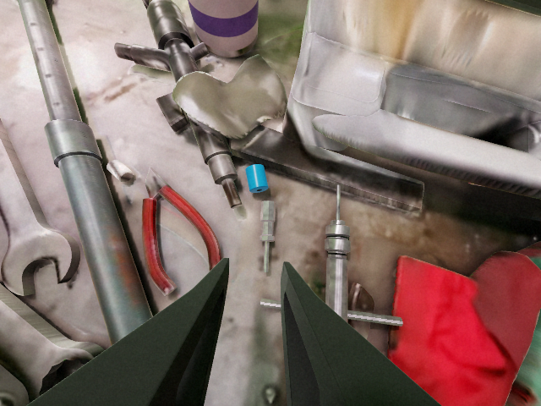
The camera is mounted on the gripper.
Prompt: Can you tell how far the dark grey injector assembly at [159, 14] is from the camera?
[A] 176 mm [B] 107 mm
Response: A

Prompt: What's the camera's distance to the grey curved sheet at [253, 87]?
[A] 108 mm [B] 63 mm [C] 183 mm
Response: C

Prompt: I want to know how far the grey ratchet wrench at [90, 179] is from the camera.
[A] 273 mm [B] 148 mm [C] 44 mm [D] 81 mm
Response: B

Prompt: How much greater is the camera distance to the flat black bar at [407, 188] than to the red handled pliers at [151, 254], in millimeters?
Response: 27 mm.

Prompt: The dark grey injector assembly at [159, 14] and the grey curved sheet at [253, 87]: distance?
[A] 206 mm [B] 102 mm
Response: B

